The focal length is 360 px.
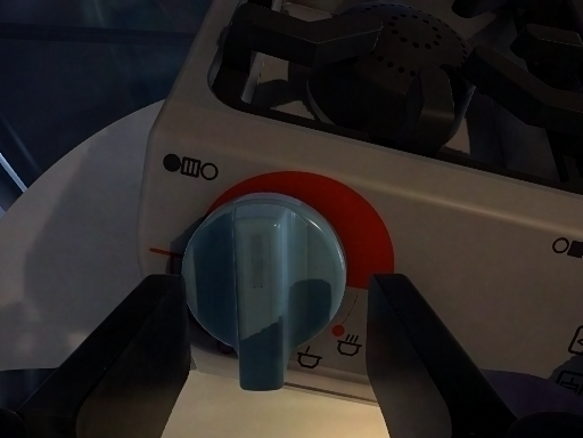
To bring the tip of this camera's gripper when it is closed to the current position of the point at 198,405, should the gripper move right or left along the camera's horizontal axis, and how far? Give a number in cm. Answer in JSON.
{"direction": "left", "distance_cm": 9.5}

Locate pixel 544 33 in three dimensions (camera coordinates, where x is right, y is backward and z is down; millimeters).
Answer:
(87, -125, -64)

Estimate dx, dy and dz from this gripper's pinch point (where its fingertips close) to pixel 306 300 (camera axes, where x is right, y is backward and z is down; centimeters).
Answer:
(0.6, -1.3, 0.0)

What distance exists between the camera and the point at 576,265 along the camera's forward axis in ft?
0.32

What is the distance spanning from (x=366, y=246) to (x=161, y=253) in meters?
0.05

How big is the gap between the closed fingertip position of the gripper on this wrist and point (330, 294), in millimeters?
17

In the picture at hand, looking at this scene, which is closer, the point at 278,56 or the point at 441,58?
the point at 278,56

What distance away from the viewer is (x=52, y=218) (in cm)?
45.5

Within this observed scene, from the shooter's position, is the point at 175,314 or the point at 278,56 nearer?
the point at 175,314

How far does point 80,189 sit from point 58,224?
0.05 metres

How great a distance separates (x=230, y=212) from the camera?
8.0cm

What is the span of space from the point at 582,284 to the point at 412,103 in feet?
0.22

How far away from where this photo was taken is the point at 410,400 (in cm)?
4.7

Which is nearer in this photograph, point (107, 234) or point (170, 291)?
point (170, 291)

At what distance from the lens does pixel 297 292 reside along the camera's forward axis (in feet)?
0.28

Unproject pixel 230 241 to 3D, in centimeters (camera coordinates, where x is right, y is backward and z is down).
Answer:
(-1.4, -8.2, 0.5)

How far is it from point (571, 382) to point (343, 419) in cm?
34.0

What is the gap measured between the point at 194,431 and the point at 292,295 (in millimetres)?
359

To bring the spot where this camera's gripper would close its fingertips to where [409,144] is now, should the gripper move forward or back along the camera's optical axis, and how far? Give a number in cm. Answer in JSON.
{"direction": "forward", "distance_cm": 2.5}

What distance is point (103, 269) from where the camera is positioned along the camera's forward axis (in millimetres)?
434

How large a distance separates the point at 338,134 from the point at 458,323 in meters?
0.06

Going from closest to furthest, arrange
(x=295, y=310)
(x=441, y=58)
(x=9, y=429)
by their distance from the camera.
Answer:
(x=9, y=429) < (x=295, y=310) < (x=441, y=58)

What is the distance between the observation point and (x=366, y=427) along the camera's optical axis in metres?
0.40

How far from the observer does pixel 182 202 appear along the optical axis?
0.299 feet

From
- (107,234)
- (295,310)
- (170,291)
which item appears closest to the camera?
(170,291)

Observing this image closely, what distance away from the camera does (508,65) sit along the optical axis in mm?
113

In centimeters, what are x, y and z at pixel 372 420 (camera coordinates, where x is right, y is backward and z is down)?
(9.0, -40.2, 22.2)
